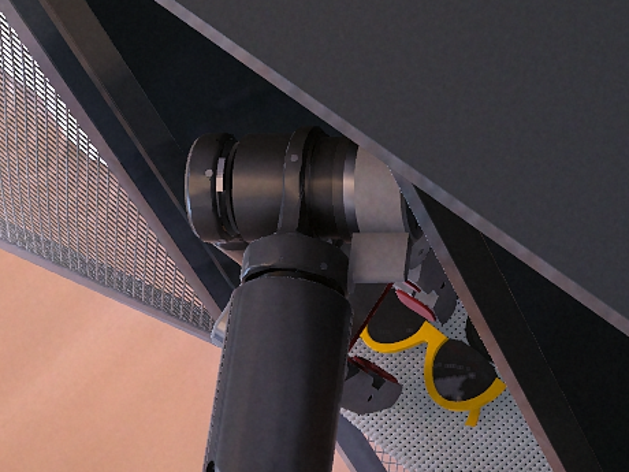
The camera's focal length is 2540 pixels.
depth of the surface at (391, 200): 132 cm
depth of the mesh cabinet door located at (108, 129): 163 cm
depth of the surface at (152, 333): 360 cm
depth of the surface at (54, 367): 362 cm
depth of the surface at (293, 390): 128 cm
